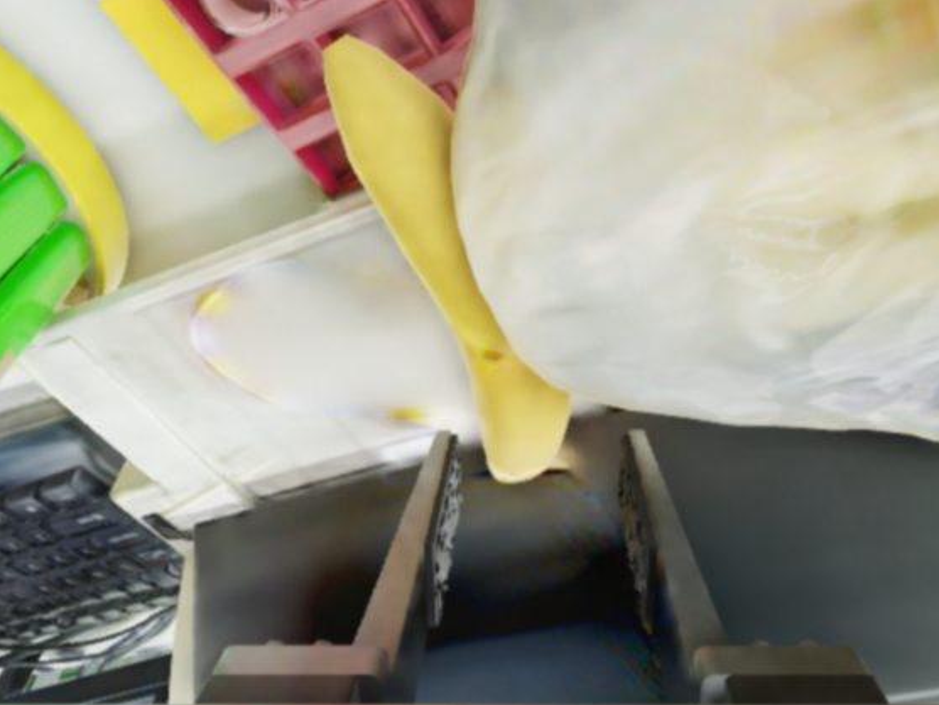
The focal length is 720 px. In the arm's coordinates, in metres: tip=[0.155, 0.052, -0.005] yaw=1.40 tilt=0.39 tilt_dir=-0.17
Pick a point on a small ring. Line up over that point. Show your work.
Small ring: pixel (235, 19)
Where the gripper would land: (539, 421)
Error right in the image ≈ -0.088 m
Error up in the image ≈ 0.095 m
Image right, in the arm's axes = (cos(yaw), sin(yaw)) = (cos(1.40), sin(1.40)) = (0.170, 0.985)
Image up, in the arm's axes = (-sin(yaw), cos(yaw)) = (-0.985, 0.170)
Move = error right · image right + error up · image up = -0.088 · (0.170, 0.985) + 0.095 · (-0.985, 0.170) = (-0.109, -0.071) m
Target = tip + move = (0.155, 0.052) + (-0.109, -0.071) = (0.046, -0.019) m
Length of the move = √((-0.109)² + (-0.071)²) = 0.130 m
Lined up to begin with (within 0.02 m)? 0.130 ≥ 0.02, so no
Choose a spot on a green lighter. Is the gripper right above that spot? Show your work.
Green lighter: pixel (24, 306)
Where the gripper would land: (539, 421)
Error right in the image ≈ -0.161 m
Error up in the image ≈ 0.022 m
Image right, in the arm's axes = (cos(yaw), sin(yaw)) = (cos(1.40), sin(1.40)) = (0.170, 0.985)
Image up, in the arm's axes = (-sin(yaw), cos(yaw)) = (-0.985, 0.170)
Move = error right · image right + error up · image up = -0.161 · (0.170, 0.985) + 0.022 · (-0.985, 0.170) = (-0.049, -0.155) m
Target = tip + move = (0.155, 0.052) + (-0.049, -0.155) = (0.106, -0.103) m
Length of the move = √((-0.049)² + (-0.155)²) = 0.163 m
Lined up (within 0.02 m)? 0.163 ≥ 0.02, so no
